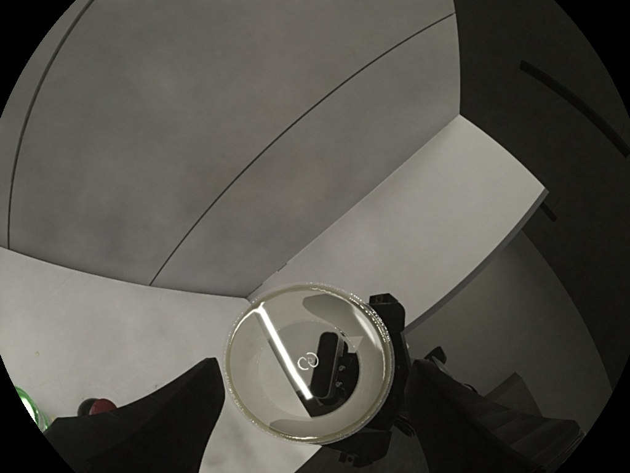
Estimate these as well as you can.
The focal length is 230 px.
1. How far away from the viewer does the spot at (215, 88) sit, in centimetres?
About 27.7 centimetres.
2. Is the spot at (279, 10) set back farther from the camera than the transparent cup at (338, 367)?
Yes.
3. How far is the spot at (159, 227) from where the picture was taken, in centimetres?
About 40.1 centimetres.
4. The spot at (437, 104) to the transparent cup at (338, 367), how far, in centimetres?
About 74.8 centimetres.
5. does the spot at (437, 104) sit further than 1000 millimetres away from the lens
No.
